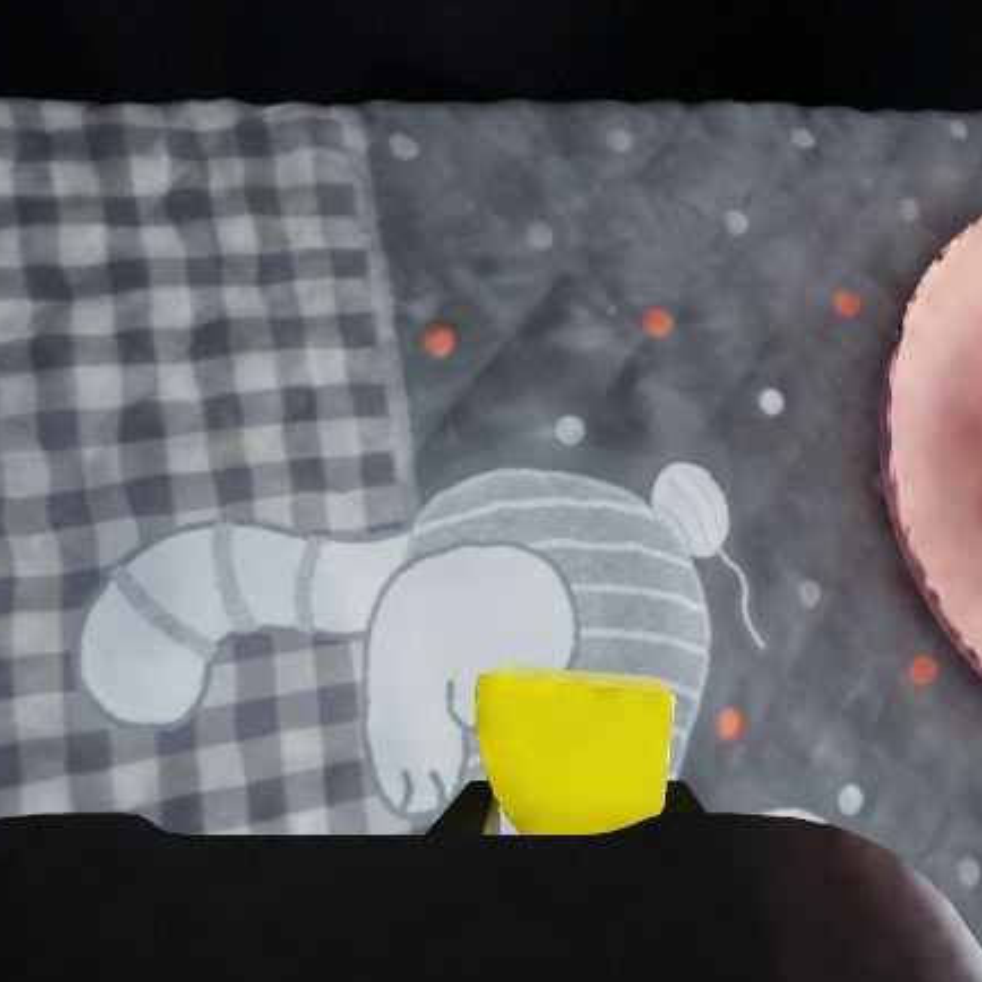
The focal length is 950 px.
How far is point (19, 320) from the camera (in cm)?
24.9
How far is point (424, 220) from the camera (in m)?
0.287
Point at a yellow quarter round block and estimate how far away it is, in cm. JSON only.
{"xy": [539, 729], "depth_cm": 13.5}
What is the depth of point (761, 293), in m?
0.316
